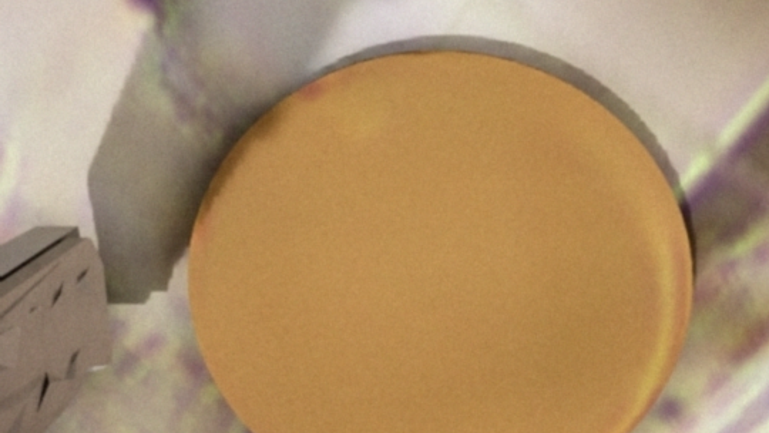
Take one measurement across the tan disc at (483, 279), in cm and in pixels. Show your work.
Physical size ~ 5.7 cm
Endpoints: (187, 279), (691, 279)
Size in the image = 691 - 187 = 504 px
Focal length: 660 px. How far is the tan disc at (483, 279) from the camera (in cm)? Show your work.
Distance = focal length * physical size / size in the image = 660 * 5.7 / 504 = 7.5 cm
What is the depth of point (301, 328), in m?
0.076
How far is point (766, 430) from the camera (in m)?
0.082
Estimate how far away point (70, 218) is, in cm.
7.5
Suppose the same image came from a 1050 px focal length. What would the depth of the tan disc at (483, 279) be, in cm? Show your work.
Distance = focal length * physical size / size in the image = 1050 * 5.7 / 504 = 11.9 cm
